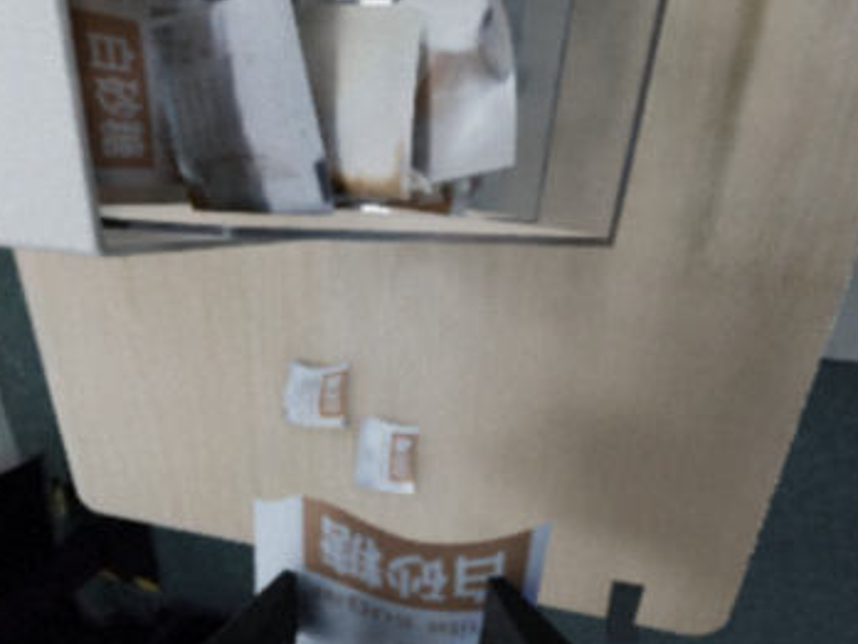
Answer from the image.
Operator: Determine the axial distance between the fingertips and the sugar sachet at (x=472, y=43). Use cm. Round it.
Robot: Looks like 7cm.
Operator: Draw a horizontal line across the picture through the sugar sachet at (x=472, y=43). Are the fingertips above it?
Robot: No.
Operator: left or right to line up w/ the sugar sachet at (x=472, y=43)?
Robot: Right, judging by the image.
